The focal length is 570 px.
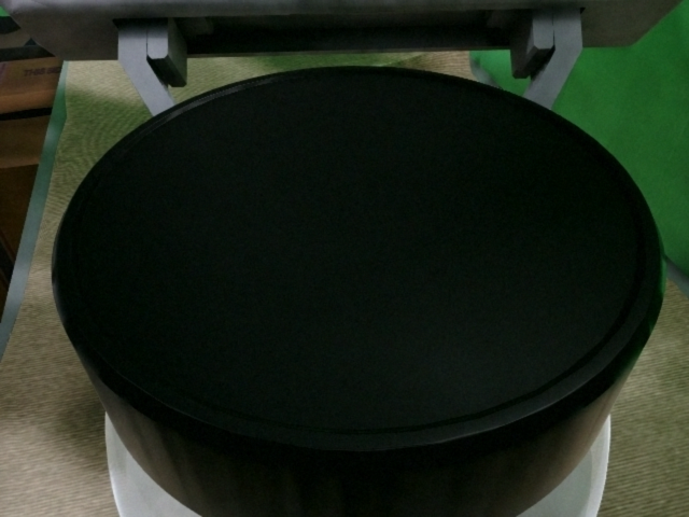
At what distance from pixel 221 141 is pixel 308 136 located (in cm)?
1.7

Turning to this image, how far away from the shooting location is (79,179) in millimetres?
384

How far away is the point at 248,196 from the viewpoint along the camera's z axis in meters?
0.099

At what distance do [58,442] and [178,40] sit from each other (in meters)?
0.176

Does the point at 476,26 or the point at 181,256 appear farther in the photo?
the point at 476,26

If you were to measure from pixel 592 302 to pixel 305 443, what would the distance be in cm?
4.5

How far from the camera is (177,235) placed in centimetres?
9.2

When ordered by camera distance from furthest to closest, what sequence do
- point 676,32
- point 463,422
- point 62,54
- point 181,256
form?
point 676,32
point 62,54
point 181,256
point 463,422

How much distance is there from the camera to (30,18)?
15.8cm

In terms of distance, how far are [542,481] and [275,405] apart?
0.130 ft

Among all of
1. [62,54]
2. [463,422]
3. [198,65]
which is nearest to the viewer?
[463,422]

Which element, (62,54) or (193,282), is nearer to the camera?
(193,282)

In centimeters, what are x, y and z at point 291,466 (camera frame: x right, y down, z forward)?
(-0.6, 2.3, 6.4)

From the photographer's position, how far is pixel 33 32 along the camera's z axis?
0.166m

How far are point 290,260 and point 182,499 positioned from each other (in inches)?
1.51

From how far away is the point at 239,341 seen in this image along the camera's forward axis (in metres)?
0.076

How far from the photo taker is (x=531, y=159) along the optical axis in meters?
0.106

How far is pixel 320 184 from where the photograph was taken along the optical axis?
0.333 ft

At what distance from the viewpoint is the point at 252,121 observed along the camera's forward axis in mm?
118

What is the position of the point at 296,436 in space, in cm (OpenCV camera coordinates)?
(-0.5, 2.0, 6.5)

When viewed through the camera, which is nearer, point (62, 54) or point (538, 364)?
point (538, 364)

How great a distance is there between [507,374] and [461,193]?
0.038 m

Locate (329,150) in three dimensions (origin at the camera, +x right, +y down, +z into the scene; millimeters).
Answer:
(-3, -21, 110)
